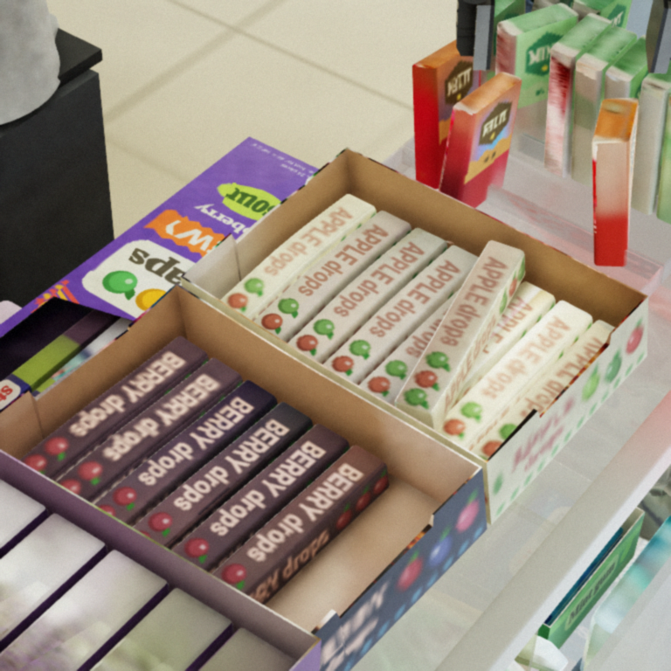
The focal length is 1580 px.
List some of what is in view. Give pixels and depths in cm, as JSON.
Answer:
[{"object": "dark candy box", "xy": [338, 509], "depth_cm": 57.9}, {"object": "red orange candy box", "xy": [617, 148], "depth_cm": 65.7}, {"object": "white candy box", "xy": [443, 369], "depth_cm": 60.9}]

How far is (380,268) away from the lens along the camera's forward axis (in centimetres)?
67.3

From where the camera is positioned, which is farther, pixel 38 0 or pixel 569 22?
pixel 38 0

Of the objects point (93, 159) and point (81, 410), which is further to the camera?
point (93, 159)

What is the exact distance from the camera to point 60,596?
0.502 metres

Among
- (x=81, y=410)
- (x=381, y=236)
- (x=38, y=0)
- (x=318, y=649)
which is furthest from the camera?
(x=38, y=0)

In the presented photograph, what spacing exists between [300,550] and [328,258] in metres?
0.155

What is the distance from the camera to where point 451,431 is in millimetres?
607

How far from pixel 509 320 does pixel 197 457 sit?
147 millimetres

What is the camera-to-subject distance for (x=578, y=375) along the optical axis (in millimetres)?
610

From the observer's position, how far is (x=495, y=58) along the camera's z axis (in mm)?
746

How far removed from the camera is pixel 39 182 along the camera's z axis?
1.251 meters

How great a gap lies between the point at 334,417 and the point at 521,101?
209mm

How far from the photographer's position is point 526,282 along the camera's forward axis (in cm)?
67.0

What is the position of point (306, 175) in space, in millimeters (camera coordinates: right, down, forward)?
(-23, -123, 1220)

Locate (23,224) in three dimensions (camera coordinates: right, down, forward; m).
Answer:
(-0.248, -0.088, 1.257)

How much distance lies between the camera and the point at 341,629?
52.7cm

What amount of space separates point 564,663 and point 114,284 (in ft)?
1.783
